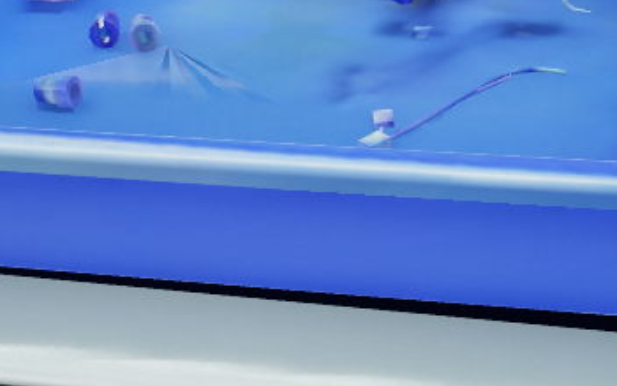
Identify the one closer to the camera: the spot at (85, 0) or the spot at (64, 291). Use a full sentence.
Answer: Comparing the spot at (85, 0) and the spot at (64, 291), the smaller distance from the camera belongs to the spot at (64, 291).
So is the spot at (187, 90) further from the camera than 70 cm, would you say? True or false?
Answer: False.
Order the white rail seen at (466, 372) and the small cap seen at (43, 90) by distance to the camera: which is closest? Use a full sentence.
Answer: Between the white rail seen at (466, 372) and the small cap seen at (43, 90), the lens is nearest to the white rail.
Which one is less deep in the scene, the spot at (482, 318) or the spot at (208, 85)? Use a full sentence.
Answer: For the spot at (482, 318) versus the spot at (208, 85), closer to the camera is the spot at (482, 318).
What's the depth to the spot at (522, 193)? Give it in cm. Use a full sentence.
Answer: The distance between the lens and the spot at (522, 193) is 35.0 cm.
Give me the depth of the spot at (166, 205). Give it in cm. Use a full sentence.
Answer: The distance between the lens and the spot at (166, 205) is 39.2 cm.
